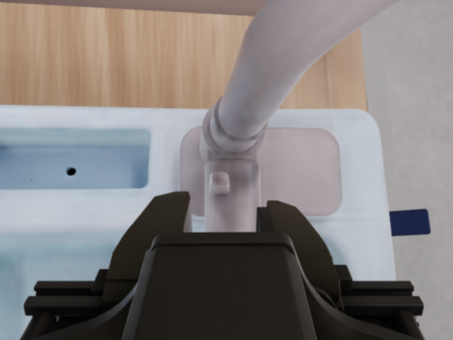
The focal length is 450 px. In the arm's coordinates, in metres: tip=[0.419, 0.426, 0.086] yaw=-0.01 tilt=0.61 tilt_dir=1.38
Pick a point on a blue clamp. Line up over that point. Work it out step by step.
Blue clamp: at (420, 217)
Spot straight below the gripper: (215, 228)
Gap right in the picture: about 0.144 m
Gap up in the picture: about 0.011 m
Picture right, in the arm's axes = (cos(yaw), sin(yaw)) = (cos(-0.01), sin(-0.01)) = (1.000, -0.010)
Picture up, in the arm's axes = (-sin(yaw), cos(yaw)) = (0.010, 1.000)
Move = gap right * picture right + gap up * picture up = 0.144 * (1.000, -0.010) + 0.011 * (0.010, 1.000) = (0.144, 0.010) m
Goal = tip + move = (0.419, 0.426) + (0.144, 0.010) = (0.563, 0.436) m
Length of the move = sqrt(0.144^2 + 0.010^2) = 0.144 m
Already lined up (within 0.02 m)? 0.144 >= 0.02, so no
